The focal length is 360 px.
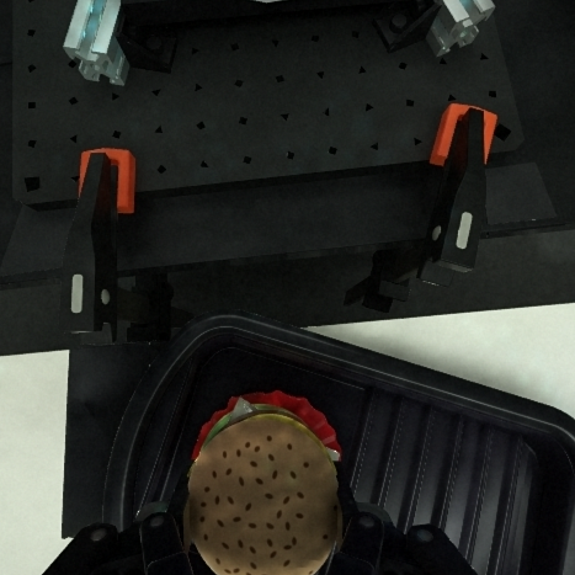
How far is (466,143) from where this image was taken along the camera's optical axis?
0.627 ft

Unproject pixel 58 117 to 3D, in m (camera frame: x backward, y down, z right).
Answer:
(-0.208, -0.103, -0.139)

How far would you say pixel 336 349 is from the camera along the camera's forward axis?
196 mm

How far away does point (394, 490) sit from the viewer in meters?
0.210

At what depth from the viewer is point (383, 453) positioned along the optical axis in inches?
8.37

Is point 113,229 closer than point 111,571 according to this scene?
No

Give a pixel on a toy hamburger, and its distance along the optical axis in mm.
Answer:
(250, 490), 137 mm

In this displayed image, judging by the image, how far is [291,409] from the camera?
0.630 feet

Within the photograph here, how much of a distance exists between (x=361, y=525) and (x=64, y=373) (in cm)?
18.8

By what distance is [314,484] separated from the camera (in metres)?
0.143

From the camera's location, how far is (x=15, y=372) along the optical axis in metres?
0.215

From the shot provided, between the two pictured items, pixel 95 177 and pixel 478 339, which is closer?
pixel 95 177

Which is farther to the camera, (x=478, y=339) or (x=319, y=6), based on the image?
(x=478, y=339)

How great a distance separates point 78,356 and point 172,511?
12.7 centimetres

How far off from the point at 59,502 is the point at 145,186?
191 millimetres

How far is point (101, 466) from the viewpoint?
208 mm

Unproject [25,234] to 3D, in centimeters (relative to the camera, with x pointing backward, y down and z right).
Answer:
(-20.9, -3.2, -15.9)

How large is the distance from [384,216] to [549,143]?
0.116m
